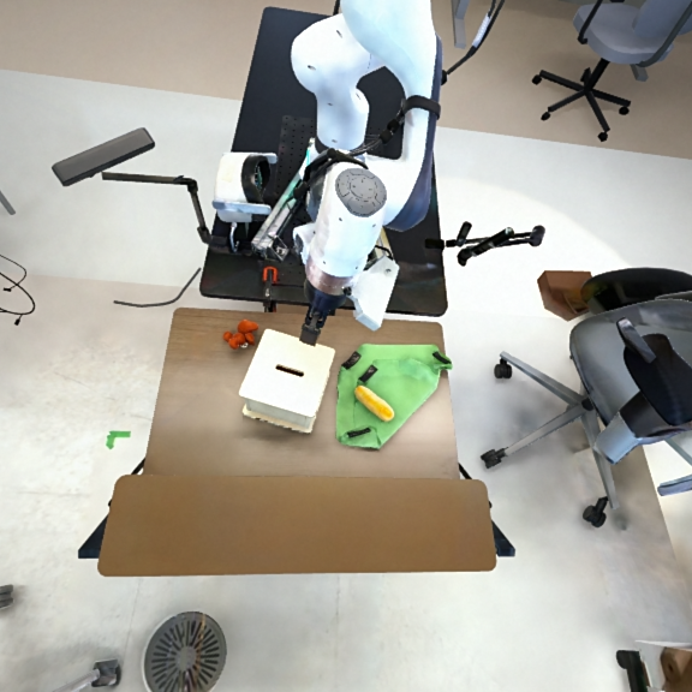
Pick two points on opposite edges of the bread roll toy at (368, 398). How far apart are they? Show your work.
Actual size: about 9.9 cm
Edges: (355, 388), (392, 417)
Size in the image = sqrt((392 - 355)^2 + (417 - 388)^2) = 47 px
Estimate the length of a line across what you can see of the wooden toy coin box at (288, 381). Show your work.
Actual size: about 14.8 cm
Edges: (248, 369), (323, 392)
Size in the image = sqrt((323 - 248)^2 + (392 - 369)^2) = 78 px
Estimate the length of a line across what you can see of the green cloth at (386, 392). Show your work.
Actual size: about 18.8 cm
Edges: (349, 357), (410, 415)
Size in the image = sqrt((410 - 349)^2 + (415 - 357)^2) = 84 px
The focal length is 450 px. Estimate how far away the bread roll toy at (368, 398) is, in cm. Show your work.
Depth = focal length * actual size / size in the image = 450 * 9.9 / 47 = 94.8 cm
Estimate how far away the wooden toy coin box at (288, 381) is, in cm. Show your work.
Depth = focal length * actual size / size in the image = 450 * 14.8 / 78 = 85.4 cm
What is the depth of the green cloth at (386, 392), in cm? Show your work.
Depth = focal length * actual size / size in the image = 450 * 18.8 / 84 = 100.7 cm
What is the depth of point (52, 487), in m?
1.467
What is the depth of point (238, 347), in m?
1.006
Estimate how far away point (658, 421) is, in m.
1.057
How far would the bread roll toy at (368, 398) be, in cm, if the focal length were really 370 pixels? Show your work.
Depth = focal length * actual size / size in the image = 370 * 9.9 / 47 = 77.9 cm
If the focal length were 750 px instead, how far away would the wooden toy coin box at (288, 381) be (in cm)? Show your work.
Depth = focal length * actual size / size in the image = 750 * 14.8 / 78 = 142.3 cm
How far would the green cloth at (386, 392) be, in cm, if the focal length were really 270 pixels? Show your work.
Depth = focal length * actual size / size in the image = 270 * 18.8 / 84 = 60.4 cm
